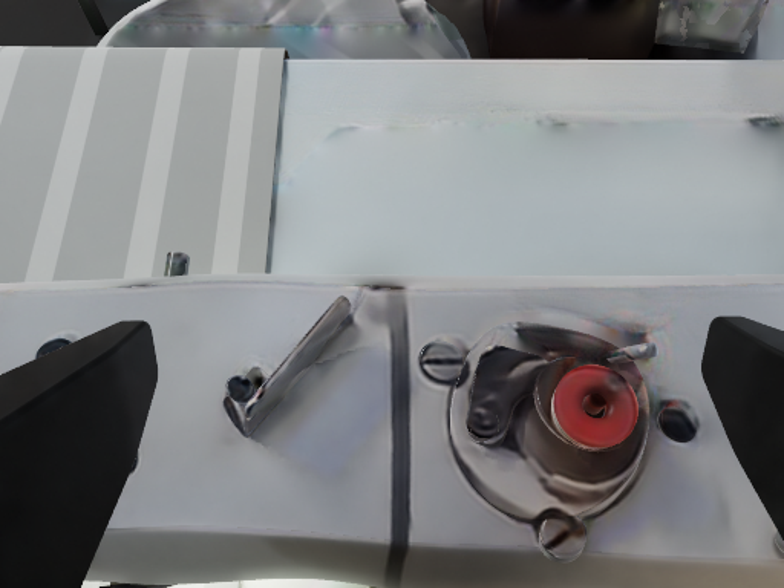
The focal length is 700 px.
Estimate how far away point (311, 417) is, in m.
0.183
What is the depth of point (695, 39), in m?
1.155
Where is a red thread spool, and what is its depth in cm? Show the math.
Position in the image: (627, 403)
Edges: (563, 376), (624, 437)
Size in pixels = sqrt((624 - 563)^2 + (437 - 376)^2) = 86 px
Physical size ≈ 2.0 cm
Distance = focal length * physical size / size in pixels = 700 * 2.0 / 86 = 16.3 cm
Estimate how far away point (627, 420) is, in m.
0.167
